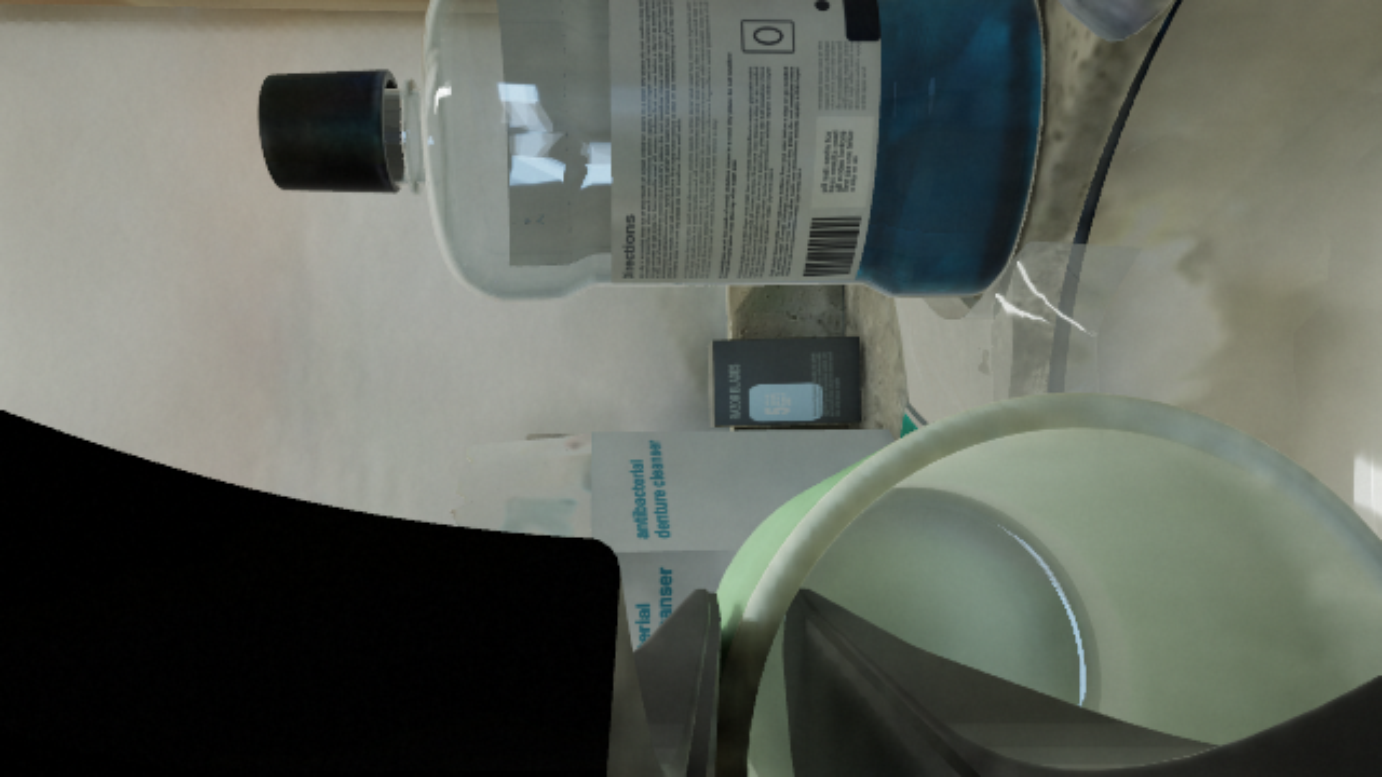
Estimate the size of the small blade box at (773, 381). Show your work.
Real size ≈ 8.9 cm
Edges: (708, 384), (861, 379)
Apparent size = √((861 − 708)² + (384 − 379)²) = 153 px
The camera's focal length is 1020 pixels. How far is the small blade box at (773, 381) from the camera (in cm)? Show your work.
Distance from the camera = focal length × real size ÷ apparent size = 1020 × 8.9 ÷ 153 = 59.3 cm
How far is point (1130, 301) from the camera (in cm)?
38.5
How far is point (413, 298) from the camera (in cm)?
62.8
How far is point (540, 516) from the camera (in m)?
0.455
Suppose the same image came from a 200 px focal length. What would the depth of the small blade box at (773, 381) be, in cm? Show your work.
Distance from the camera = focal length × real size ÷ apparent size = 200 × 8.9 ÷ 153 = 11.6 cm
